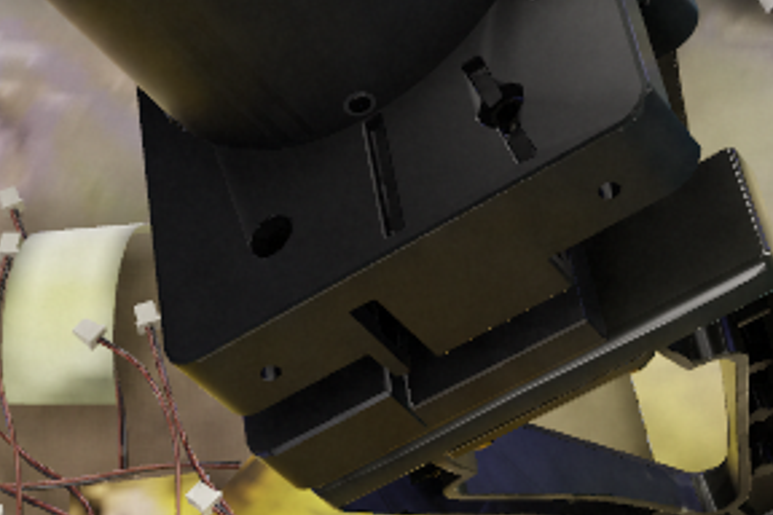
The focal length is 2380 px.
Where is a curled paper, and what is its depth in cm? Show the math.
Position in the image: (49, 293)
Opposite edges: (48, 404), (84, 228)
Size in pixels = sqrt((84 - 48)^2 + (404 - 228)^2) = 180 px
True size: about 3.1 cm
Distance = focal length * true size / size in pixels = 2380 * 3.1 / 180 = 41.0 cm
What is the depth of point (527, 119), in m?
0.259
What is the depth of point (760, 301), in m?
0.283
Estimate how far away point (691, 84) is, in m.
0.404
